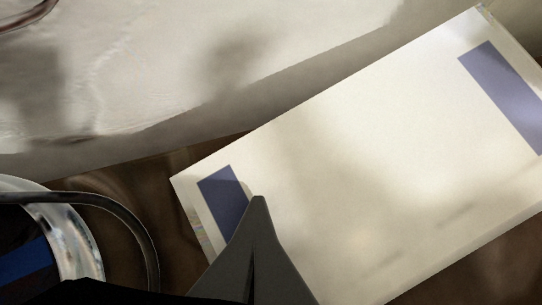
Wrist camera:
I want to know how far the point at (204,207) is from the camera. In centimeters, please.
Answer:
About 13.8 cm.
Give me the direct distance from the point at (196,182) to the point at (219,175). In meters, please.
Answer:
Close to 0.011 m.
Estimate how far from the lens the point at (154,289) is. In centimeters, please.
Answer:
14.5 cm, roughly.
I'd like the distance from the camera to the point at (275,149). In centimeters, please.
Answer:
That's 14.1 cm.
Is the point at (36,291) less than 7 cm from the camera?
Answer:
no
